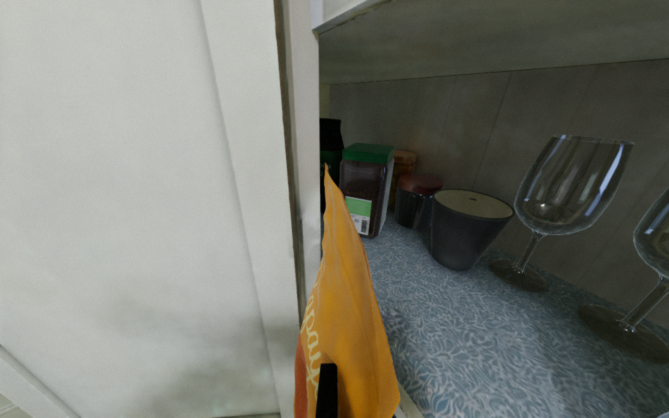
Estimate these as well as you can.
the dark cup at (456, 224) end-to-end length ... 11.8 cm
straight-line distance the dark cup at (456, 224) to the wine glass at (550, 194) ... 9.7 cm
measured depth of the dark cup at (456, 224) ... 27.4 cm
